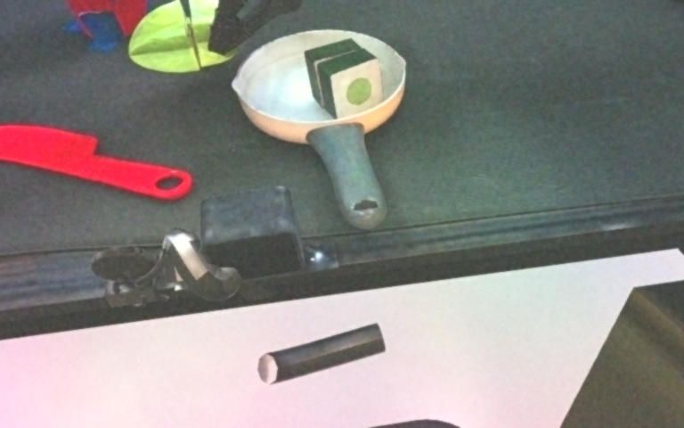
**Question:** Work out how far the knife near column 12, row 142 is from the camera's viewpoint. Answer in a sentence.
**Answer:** Its depth is about 0.376 m.

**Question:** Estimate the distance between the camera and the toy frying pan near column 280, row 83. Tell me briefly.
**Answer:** 0.407 m, roughly.

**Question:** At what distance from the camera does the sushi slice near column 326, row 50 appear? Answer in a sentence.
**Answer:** The depth is 0.370 m.

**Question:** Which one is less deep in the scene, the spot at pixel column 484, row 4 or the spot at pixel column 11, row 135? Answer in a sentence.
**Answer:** The spot at pixel column 11, row 135 is in front.

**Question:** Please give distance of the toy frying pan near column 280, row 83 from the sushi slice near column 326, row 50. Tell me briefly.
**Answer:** Looks like 0.053 m.

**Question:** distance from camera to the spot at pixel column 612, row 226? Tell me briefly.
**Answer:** About 0.292 m.

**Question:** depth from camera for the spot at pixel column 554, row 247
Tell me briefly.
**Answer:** Close to 0.295 m.

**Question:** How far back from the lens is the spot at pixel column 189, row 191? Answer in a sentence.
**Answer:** The spot at pixel column 189, row 191 sits about 0.330 m away.

